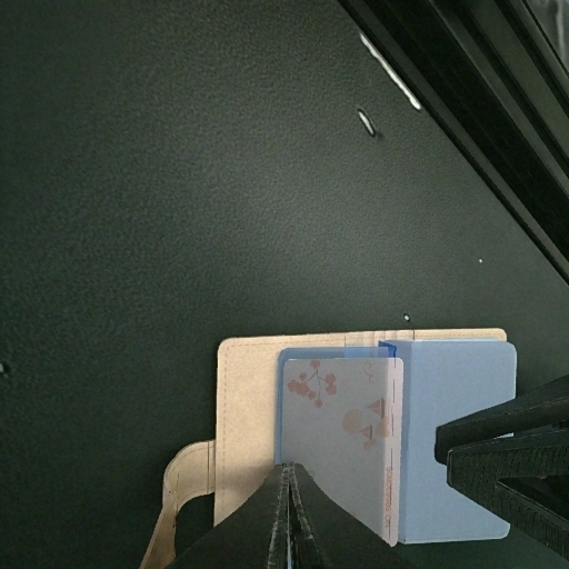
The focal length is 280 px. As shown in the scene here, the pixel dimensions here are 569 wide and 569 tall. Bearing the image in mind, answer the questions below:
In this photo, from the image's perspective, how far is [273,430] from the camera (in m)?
0.121

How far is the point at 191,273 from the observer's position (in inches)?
4.40

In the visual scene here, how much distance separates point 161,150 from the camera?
10.7 cm

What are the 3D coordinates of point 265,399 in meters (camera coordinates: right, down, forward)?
(-0.008, 0.048, 0.119)

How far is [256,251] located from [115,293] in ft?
0.181

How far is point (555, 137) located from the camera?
0.594ft

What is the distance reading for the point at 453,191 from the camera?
15.6cm

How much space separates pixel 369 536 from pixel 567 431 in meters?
0.096

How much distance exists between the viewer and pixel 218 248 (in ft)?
0.377

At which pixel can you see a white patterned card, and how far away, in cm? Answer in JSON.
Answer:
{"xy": [392, 479], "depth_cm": 12.7}

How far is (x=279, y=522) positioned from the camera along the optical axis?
69 mm

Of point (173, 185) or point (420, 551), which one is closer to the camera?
point (173, 185)

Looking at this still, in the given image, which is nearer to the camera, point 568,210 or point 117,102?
point 117,102

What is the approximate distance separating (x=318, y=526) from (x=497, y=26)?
0.251 meters

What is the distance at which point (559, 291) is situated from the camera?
0.623ft

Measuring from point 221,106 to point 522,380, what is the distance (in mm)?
230

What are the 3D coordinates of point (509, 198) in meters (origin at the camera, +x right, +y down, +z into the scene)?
(0.156, -0.060, 0.197)

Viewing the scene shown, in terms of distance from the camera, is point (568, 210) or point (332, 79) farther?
point (568, 210)
